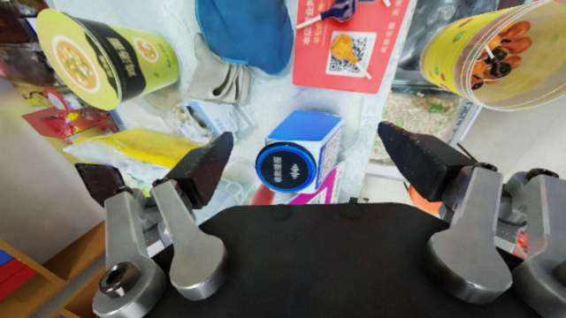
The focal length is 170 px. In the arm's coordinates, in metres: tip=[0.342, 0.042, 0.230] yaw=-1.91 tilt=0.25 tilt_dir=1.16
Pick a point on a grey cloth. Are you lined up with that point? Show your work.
Grey cloth: at (207, 80)
Going straight down, the gripper lands at: (321, 89)
Offset right in the picture ≈ -0.152 m
Offset up in the picture ≈ 0.027 m
Picture right, in the arm's axes = (cos(yaw), sin(yaw)) = (cos(-1.91), sin(-1.91)) = (-0.333, -0.943)
Picture up, in the arm's axes = (-sin(yaw), cos(yaw)) = (0.943, -0.333)
Move = offset right · picture right + offset up · picture up = -0.152 · (-0.333, -0.943) + 0.027 · (0.943, -0.333) = (0.076, 0.134) m
Goal = tip + move = (0.342, 0.042) + (0.076, 0.134) = (0.418, 0.176) m
Distance to move = √(0.076² + 0.134²) = 0.154 m
Lined up (within 0.02 m)? 0.154 ≥ 0.02, so no
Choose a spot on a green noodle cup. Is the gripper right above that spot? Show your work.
Green noodle cup: at (148, 58)
Going straight down, the gripper lands at: (321, 89)
Offset right in the picture ≈ -0.231 m
Offset up in the picture ≈ 0.060 m
Picture right, in the arm's axes = (cos(yaw), sin(yaw)) = (cos(-1.91), sin(-1.91)) = (-0.333, -0.943)
Picture up, in the arm's axes = (-sin(yaw), cos(yaw)) = (0.943, -0.333)
Move = offset right · picture right + offset up · picture up = -0.231 · (-0.333, -0.943) + 0.060 · (0.943, -0.333) = (0.134, 0.198) m
Goal = tip + move = (0.342, 0.042) + (0.134, 0.198) = (0.476, 0.240) m
Distance to move = √(0.134² + 0.198²) = 0.239 m
Lined up (within 0.02 m)? 0.239 ≥ 0.02, so no
